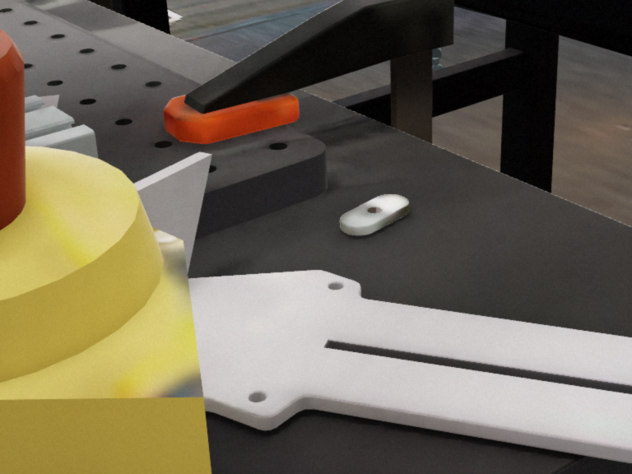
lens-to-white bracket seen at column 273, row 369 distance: 26.6 cm
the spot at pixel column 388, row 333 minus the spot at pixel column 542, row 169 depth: -108.8 cm
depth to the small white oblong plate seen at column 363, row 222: 33.3 cm
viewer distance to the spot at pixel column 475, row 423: 24.5 cm
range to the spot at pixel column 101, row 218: 19.7 cm
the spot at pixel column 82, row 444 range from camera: 17.8 cm
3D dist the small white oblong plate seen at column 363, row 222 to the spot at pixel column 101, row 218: 14.4 cm
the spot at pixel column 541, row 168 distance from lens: 136.2 cm
